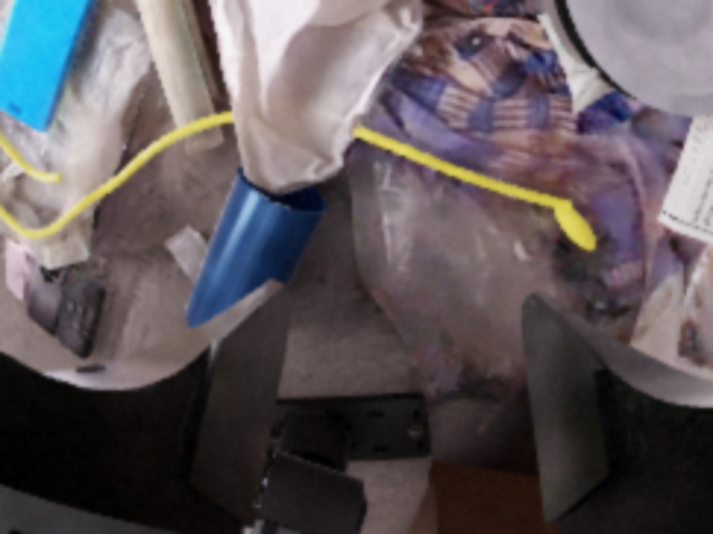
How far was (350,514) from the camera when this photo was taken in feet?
1.101

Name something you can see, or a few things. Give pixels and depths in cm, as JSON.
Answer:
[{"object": "bright blue block", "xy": [60, 7], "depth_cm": 32.8}]

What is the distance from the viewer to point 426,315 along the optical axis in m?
0.375

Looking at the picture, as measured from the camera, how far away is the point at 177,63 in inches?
13.27

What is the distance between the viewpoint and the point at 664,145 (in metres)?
0.319

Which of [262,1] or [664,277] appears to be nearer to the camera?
[262,1]

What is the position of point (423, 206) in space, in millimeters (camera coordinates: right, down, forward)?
(43, -39, 338)

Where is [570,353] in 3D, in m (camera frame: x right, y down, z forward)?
(0.043, 0.018, 0.102)

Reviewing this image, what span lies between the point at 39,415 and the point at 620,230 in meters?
0.380

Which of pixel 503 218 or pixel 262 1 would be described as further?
pixel 503 218

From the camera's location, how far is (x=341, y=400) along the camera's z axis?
0.454 meters

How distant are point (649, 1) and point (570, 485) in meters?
0.267

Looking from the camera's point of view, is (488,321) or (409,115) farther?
(488,321)

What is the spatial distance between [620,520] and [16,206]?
19.18 inches

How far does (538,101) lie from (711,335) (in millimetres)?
229

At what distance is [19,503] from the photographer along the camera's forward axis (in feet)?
0.103

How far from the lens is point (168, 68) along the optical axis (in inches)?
13.31

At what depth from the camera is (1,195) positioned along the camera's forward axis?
40.7 cm
